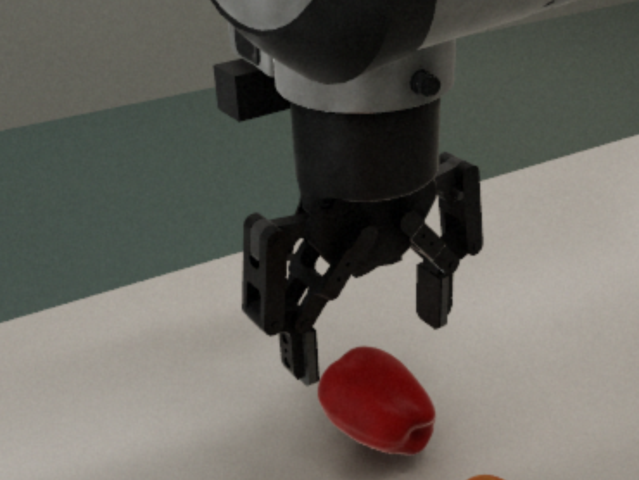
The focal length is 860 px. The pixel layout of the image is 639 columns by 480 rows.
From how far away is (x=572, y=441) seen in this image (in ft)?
1.74

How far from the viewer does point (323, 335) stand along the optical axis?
2.087ft

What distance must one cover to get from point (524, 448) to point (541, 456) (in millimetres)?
12

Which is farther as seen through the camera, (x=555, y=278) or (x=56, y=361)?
(x=555, y=278)

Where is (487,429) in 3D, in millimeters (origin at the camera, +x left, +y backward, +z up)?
(-108, -542, -121)

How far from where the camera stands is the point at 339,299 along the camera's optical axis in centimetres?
67.8

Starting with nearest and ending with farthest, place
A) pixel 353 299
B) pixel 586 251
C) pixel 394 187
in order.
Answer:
pixel 394 187
pixel 353 299
pixel 586 251

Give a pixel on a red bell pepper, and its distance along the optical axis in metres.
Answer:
(379,408), 0.486 metres

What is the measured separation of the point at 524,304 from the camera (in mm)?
663

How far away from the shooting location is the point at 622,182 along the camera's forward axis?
84.3cm

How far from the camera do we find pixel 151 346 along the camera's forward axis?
632 millimetres

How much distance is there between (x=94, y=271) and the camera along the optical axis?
235.7 centimetres

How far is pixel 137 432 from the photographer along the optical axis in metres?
0.55

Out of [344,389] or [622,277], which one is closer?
[344,389]

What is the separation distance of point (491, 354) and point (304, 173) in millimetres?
252

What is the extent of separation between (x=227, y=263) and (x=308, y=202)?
1.020 ft

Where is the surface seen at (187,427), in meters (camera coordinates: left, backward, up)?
(0.086, -0.554, -0.122)

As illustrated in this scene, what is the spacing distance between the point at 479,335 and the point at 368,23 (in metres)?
0.42
